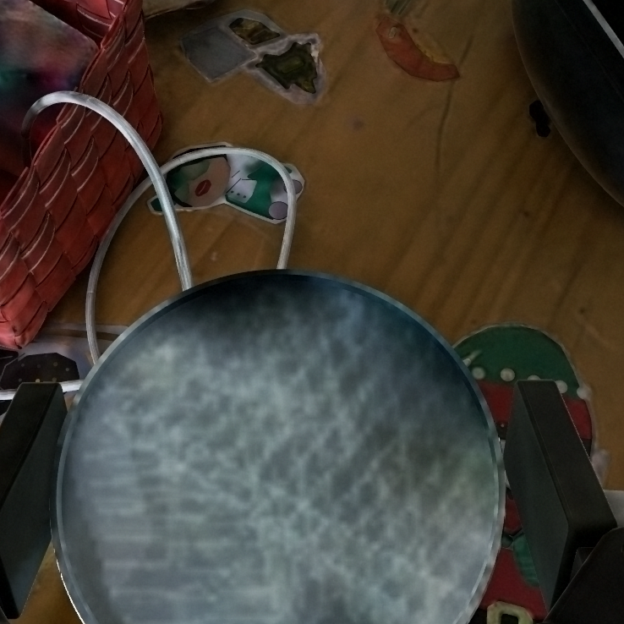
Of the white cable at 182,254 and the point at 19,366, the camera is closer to the white cable at 182,254.
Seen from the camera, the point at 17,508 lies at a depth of 12 cm.
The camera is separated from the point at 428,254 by 32 cm.
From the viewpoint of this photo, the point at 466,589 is 13 cm away.
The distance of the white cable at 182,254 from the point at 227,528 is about 10 cm.
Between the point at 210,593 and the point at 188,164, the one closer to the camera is the point at 210,593.
